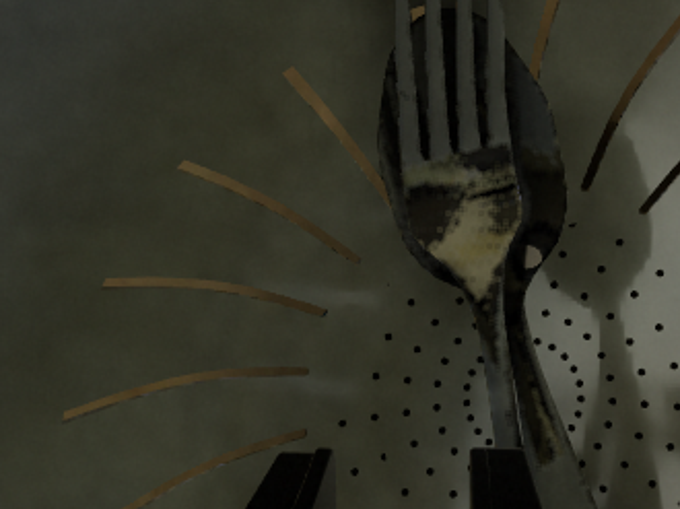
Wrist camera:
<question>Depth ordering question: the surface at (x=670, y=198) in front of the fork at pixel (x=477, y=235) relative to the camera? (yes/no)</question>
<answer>No.</answer>
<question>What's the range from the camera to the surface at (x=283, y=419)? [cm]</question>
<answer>20.6 cm.</answer>
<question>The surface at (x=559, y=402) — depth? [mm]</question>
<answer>212 mm.</answer>
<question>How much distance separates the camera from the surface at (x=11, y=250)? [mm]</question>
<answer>112 mm.</answer>
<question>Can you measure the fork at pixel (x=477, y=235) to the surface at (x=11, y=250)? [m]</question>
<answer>0.089 m.</answer>
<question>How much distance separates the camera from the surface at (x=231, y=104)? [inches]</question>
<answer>5.3 in.</answer>
